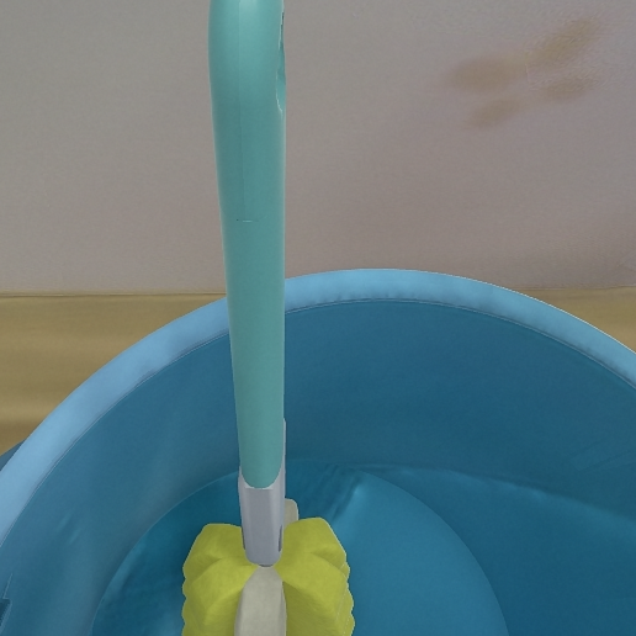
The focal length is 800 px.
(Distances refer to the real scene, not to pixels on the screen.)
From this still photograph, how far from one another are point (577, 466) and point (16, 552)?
0.503 ft

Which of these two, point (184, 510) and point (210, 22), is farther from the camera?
point (184, 510)

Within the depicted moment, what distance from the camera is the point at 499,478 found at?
10.35 inches

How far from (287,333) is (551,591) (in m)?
0.145

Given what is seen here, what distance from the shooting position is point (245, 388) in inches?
5.89

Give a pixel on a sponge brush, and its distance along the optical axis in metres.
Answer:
(256, 603), 0.228 metres

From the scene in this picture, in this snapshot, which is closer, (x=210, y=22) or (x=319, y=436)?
(x=210, y=22)

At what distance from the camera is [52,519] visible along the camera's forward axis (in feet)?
0.587

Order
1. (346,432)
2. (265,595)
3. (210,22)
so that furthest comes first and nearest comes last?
1. (346,432)
2. (265,595)
3. (210,22)

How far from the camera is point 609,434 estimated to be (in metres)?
0.214

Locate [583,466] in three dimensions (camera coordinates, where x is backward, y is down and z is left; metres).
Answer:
(-0.229, 0.043, -0.076)

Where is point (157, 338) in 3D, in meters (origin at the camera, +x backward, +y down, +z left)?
(-0.174, 0.004, 0.035)

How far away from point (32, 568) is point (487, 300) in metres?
0.124

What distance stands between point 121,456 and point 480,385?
100mm

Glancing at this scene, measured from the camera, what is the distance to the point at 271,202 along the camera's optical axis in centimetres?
11.5

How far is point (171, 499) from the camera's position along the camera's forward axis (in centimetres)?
27.7

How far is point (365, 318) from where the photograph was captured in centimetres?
19.8

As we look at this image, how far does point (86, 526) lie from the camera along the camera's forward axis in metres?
0.210
